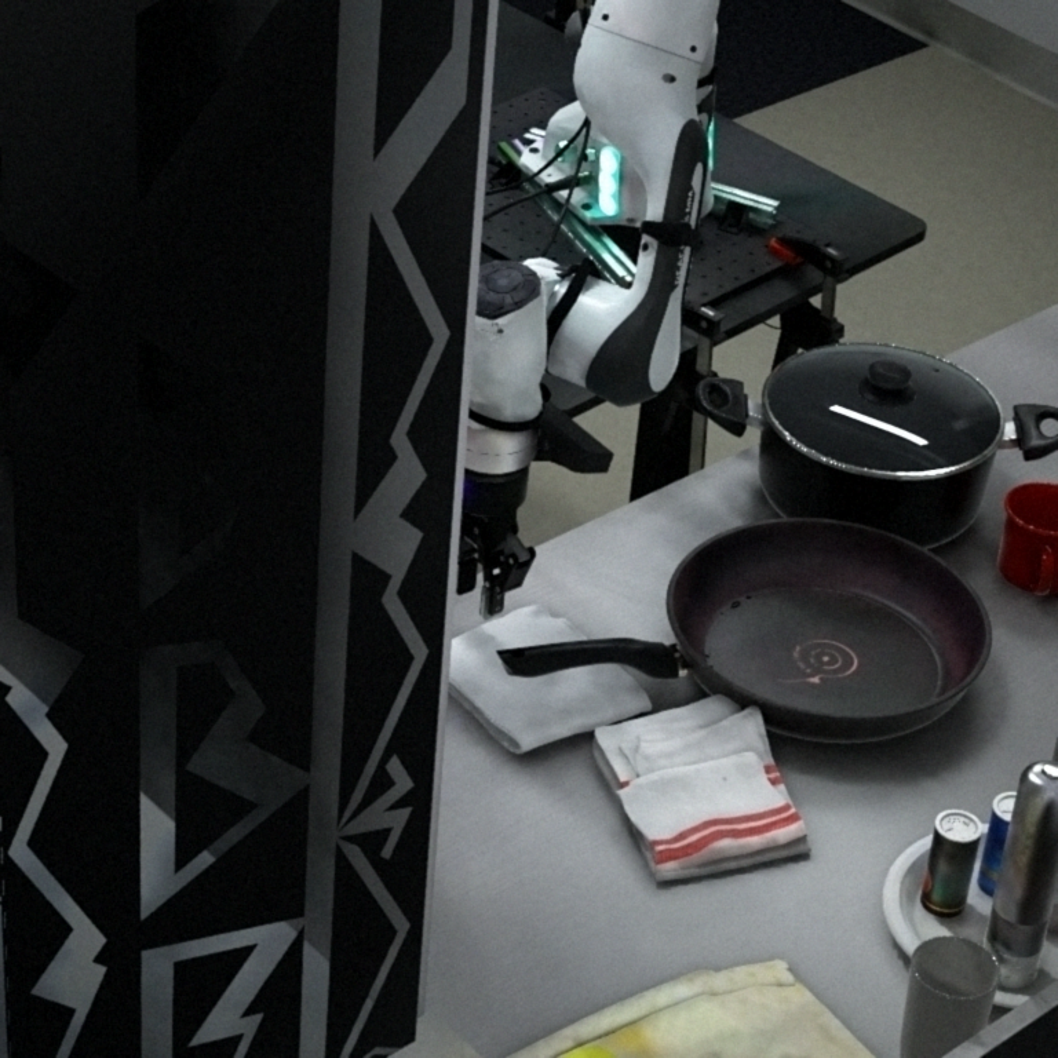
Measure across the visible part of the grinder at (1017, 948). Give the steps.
Actual size ~ 4.9 cm
Opposite edges: (983, 941), (1041, 954)
Apparent size = sqrt((1041 - 983)**2 + (954 - 941)**2) = 59 px
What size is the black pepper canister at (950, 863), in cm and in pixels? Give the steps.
Actual size ~ 9.8 cm
Opposite edges: (940, 917), (961, 810)
Apparent size = sqrt((961 - 940)**2 + (917 - 810)**2) = 109 px
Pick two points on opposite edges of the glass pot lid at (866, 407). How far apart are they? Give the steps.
Actual size ~ 24.9 cm
Opposite edges: (762, 390), (1003, 431)
Apparent size = sqrt((1003 - 762)**2 + (431 - 390)**2) = 244 px
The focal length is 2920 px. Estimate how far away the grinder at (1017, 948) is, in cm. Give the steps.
Depth = focal length * actual size / apparent size = 2920 * 4.9 / 59 = 242.5 cm
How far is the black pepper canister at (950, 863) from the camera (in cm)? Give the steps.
Depth = focal length * actual size / apparent size = 2920 * 9.8 / 109 = 262.5 cm
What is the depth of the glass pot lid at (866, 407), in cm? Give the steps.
Depth = focal length * actual size / apparent size = 2920 * 24.9 / 244 = 298.0 cm
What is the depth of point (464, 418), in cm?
147.0
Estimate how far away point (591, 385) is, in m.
2.62
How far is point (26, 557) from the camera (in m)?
1.28
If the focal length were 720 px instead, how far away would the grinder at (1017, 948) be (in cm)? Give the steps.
Depth = focal length * actual size / apparent size = 720 * 4.9 / 59 = 59.8 cm
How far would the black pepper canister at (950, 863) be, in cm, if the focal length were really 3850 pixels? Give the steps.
Depth = focal length * actual size / apparent size = 3850 * 9.8 / 109 = 346.1 cm
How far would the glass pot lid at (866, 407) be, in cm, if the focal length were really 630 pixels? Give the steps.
Depth = focal length * actual size / apparent size = 630 * 24.9 / 244 = 64.3 cm
